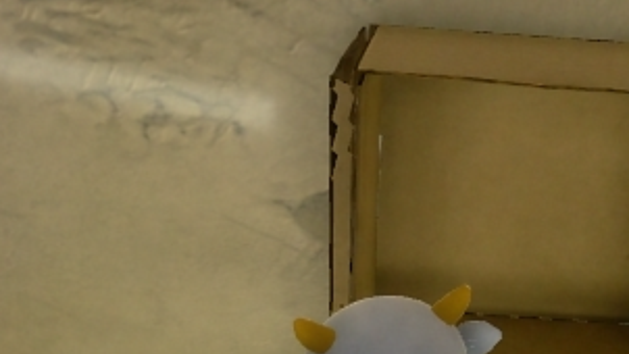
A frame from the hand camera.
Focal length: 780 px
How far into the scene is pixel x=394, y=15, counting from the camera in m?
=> 0.243
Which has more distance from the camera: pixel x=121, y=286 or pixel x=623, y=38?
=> pixel x=121, y=286
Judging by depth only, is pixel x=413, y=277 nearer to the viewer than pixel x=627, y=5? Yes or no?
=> No.
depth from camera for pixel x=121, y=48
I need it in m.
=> 0.262
